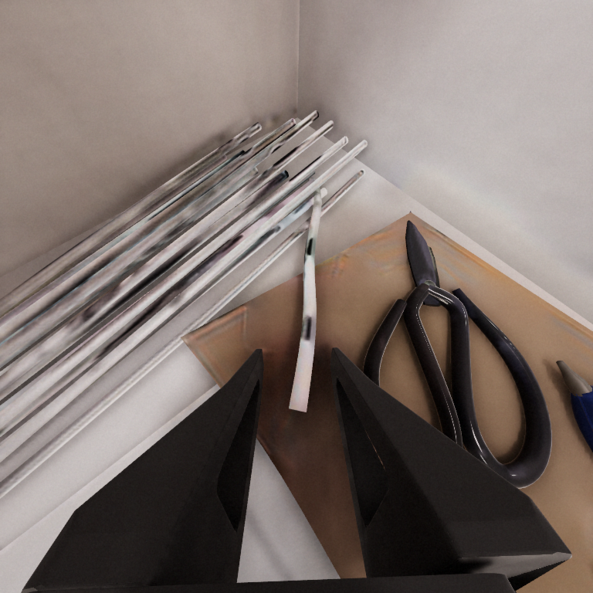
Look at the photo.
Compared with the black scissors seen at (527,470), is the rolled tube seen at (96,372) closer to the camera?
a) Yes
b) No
b) No
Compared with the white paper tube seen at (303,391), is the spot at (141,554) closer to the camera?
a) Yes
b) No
a) Yes
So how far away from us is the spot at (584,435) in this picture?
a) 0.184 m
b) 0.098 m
b) 0.098 m
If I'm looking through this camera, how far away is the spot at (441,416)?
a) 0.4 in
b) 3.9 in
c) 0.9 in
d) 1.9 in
b) 3.9 in
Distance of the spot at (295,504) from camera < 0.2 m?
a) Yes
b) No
a) Yes
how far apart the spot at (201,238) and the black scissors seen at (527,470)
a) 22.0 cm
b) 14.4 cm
a) 22.0 cm
